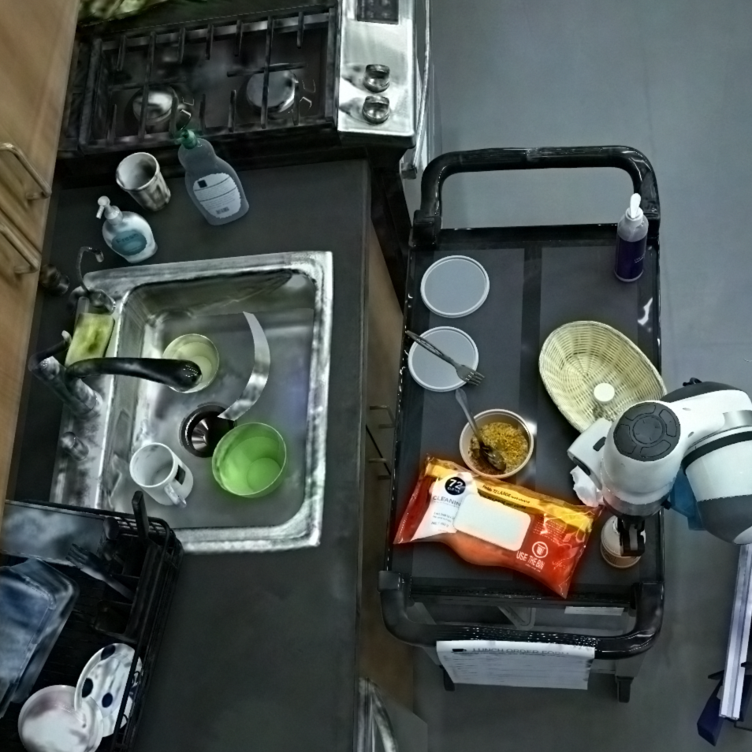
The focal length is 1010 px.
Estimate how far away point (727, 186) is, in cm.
265.3
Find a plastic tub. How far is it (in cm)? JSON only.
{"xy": [524, 429], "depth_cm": 163.3}
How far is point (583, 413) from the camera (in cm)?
164.5
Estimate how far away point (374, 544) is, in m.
1.887
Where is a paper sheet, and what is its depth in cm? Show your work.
Position in the image: (464, 668)
Endpoints: (439, 660), (590, 667)
Apparent size = sqrt((590 - 439)^2 + (667 - 660)^2) = 151 px
Actual size: about 22.2 cm
Depth = focal length * actual size / apparent size = 1010 * 22.2 / 151 = 148.5 cm
